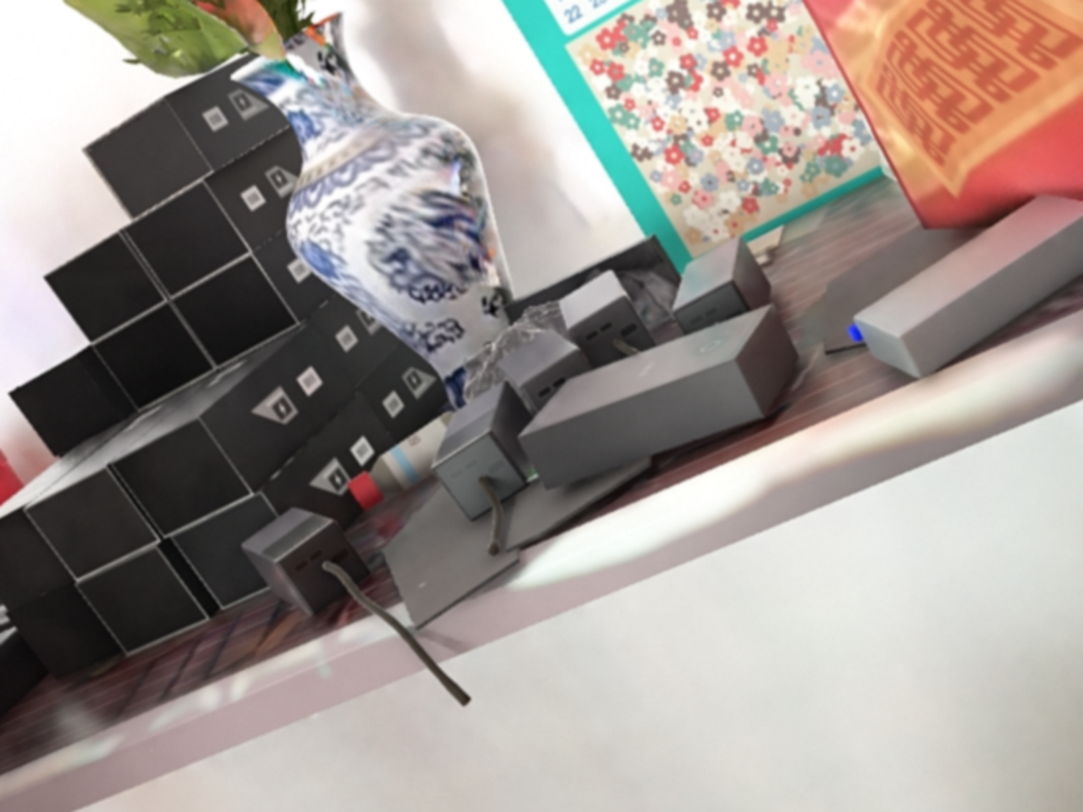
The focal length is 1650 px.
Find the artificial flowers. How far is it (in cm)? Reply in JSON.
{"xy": [200, 30], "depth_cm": 137.5}
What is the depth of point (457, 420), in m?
1.229
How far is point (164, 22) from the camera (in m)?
1.390
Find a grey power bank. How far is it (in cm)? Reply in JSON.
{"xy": [303, 563], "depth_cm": 116.7}
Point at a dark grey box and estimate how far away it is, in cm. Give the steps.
Location: (725, 396)
Edges: (543, 486), (798, 354)
Size in pixels = √((798 − 543)² + (486 − 354)²) = 287 px
Physical size ≈ 18.8 cm
Distance = focal length × physical size / size in pixels = 1650 × 18.8 / 287 = 108.1 cm
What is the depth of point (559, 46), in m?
1.467
